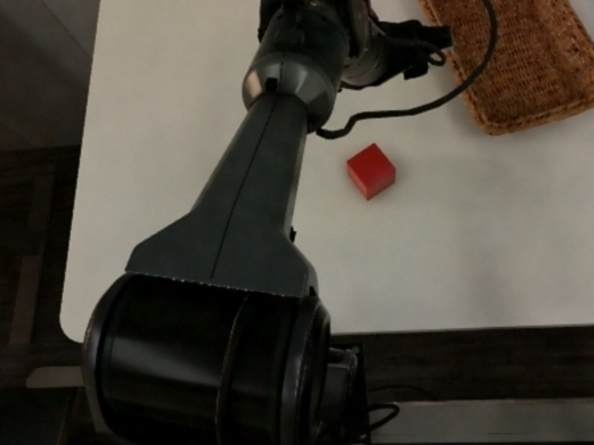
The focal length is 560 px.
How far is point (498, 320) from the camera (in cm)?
69.6
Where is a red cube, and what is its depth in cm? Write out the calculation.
Position in the image: (380, 170)
Edges: (357, 153), (385, 189)
Size in pixels = √((385 − 357)² + (189 − 153)²) = 46 px
True size ≈ 6.6 cm
Distance from the camera = focal length × true size ÷ size in pixels = 560 × 6.6 ÷ 46 = 80.3 cm
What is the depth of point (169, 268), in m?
0.24
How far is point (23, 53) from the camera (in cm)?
131.5
